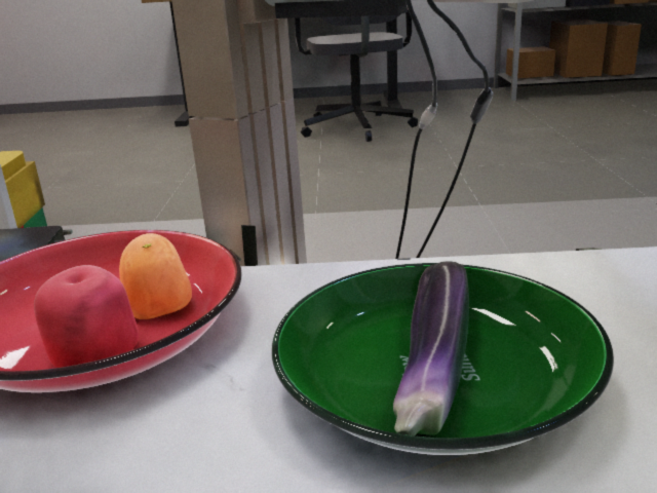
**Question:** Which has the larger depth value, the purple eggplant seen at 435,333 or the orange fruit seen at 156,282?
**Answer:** That's the orange fruit.

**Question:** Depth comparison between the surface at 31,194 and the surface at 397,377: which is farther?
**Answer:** The surface at 31,194 is the farther one.

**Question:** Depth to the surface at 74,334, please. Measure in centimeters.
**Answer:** Somewhere near 43.1 cm.

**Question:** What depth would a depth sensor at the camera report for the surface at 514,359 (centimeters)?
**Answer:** 44.3 cm from the camera.

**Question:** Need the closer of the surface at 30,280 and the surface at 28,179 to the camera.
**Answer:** The surface at 30,280.

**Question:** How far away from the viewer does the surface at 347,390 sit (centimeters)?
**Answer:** It's roughly 42.2 cm from the lens.

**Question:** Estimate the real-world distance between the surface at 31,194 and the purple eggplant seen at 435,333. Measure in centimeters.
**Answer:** Straight line: 186.2 cm.

